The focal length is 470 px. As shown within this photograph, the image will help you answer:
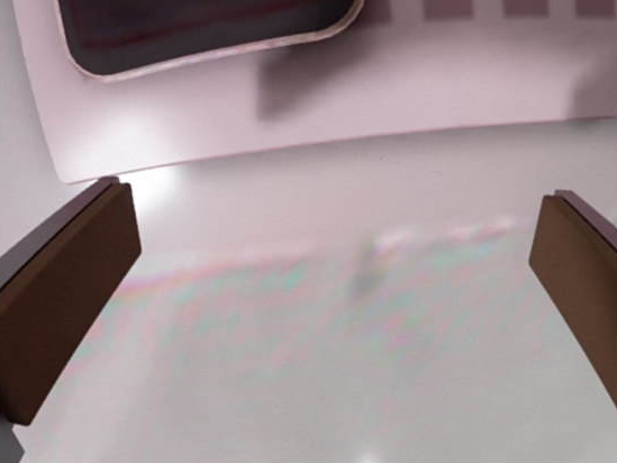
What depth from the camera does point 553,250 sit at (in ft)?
0.245

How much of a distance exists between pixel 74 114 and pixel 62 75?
0.47 inches

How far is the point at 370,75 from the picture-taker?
115 millimetres

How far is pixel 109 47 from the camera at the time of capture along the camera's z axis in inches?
4.04

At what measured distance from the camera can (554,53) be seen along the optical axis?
0.107 metres

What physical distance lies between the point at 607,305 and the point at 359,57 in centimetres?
8.4

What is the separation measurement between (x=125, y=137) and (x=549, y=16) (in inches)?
4.72

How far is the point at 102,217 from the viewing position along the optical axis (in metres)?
0.072

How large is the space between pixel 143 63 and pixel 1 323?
0.254 feet

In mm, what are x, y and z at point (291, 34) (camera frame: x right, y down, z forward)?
(-4, -44, 100)

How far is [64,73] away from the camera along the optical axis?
11.8 cm

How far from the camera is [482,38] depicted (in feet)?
0.354

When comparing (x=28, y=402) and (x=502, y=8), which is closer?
(x=28, y=402)

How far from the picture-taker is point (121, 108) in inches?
4.81

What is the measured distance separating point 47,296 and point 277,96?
0.081m

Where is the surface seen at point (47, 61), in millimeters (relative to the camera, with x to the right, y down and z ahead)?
(-76, -49, 117)

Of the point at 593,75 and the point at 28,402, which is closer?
the point at 28,402

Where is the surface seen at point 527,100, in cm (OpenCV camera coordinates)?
(5.8, -3.5, 11.4)

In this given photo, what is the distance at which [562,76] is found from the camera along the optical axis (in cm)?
11.0

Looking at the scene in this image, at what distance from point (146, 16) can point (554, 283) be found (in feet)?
0.339
